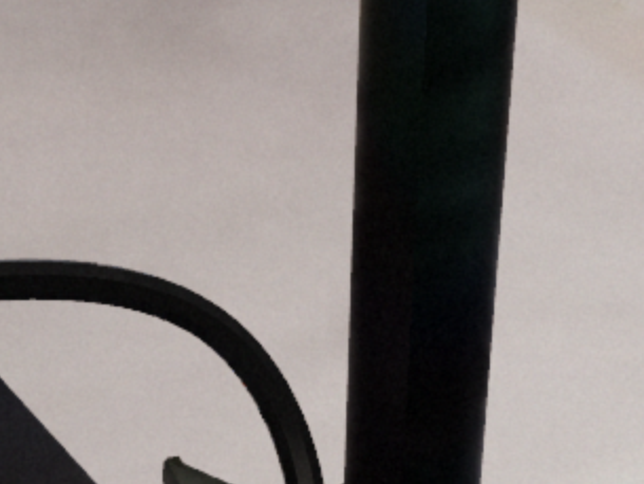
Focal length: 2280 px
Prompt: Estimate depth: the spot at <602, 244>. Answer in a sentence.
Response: The spot at <602, 244> appears at a camera distance of 1.60 m.

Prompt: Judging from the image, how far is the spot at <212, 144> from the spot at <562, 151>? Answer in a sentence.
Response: The spot at <212, 144> and the spot at <562, 151> sit about 0.26 m from each other.

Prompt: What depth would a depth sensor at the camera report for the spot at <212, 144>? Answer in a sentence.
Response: The spot at <212, 144> lies at roughly 1.68 m from the camera.

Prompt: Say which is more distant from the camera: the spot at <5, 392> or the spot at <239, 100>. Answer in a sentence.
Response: Comparing how far the spot at <5, 392> and the spot at <239, 100> are from the camera, the farther is the spot at <239, 100>.

